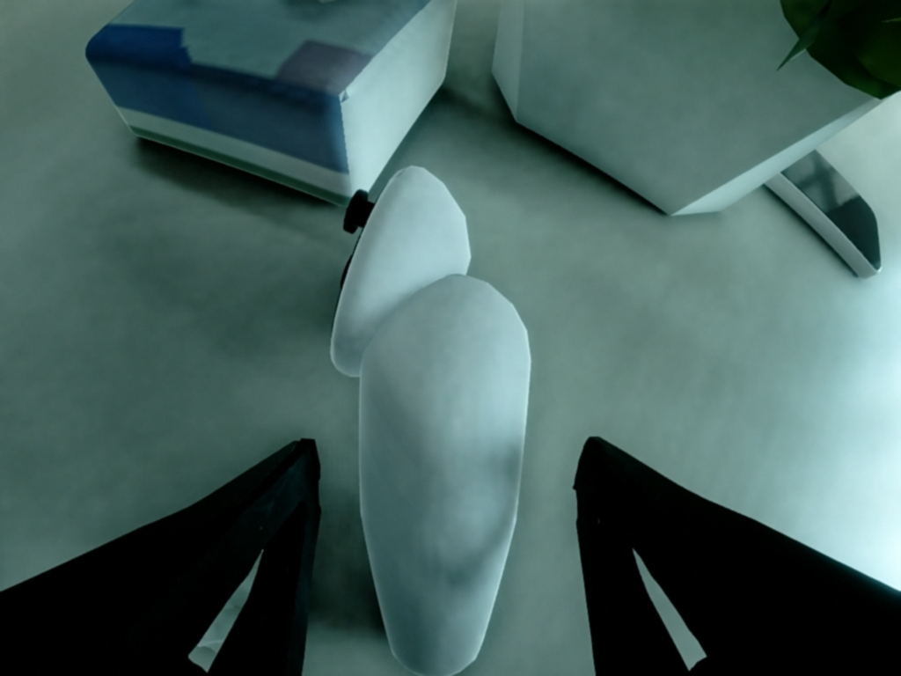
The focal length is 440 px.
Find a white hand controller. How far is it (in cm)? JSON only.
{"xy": [424, 363], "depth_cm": 8.3}
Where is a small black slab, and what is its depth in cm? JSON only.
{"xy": [812, 187], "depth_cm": 17.6}
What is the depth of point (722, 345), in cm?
15.4
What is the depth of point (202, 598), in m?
0.04
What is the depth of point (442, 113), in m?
0.17
